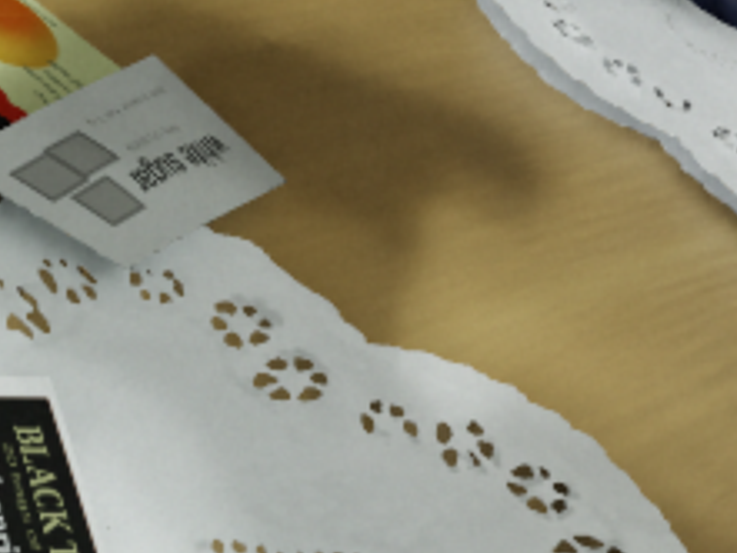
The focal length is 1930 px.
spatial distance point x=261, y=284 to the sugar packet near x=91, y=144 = 42 millimetres
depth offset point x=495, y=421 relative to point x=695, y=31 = -170 millimetres
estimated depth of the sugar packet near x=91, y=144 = 367 millimetres
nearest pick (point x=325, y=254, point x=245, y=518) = point x=245, y=518
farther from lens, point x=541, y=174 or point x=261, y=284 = point x=541, y=174
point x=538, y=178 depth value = 446 millimetres
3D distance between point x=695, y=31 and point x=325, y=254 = 190 millimetres
